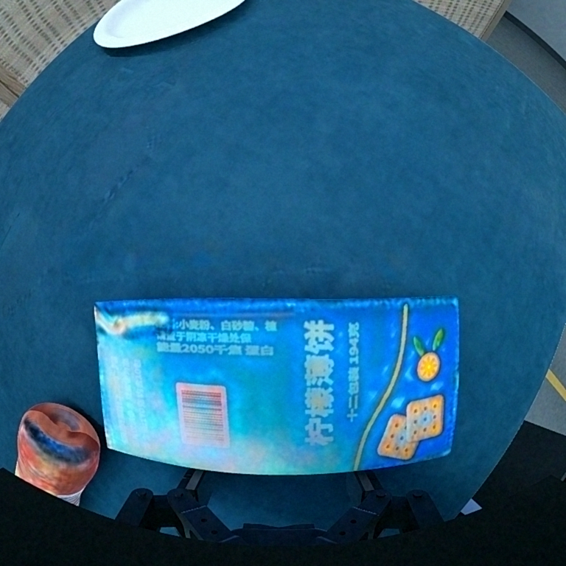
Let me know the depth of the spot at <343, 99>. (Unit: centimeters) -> about 19.9 cm
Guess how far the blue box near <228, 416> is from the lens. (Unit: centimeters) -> about 13.8 cm
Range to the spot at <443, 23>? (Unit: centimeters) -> about 22.1 cm
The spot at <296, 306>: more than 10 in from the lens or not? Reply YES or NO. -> NO
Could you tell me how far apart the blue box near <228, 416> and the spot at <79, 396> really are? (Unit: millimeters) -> about 136 mm
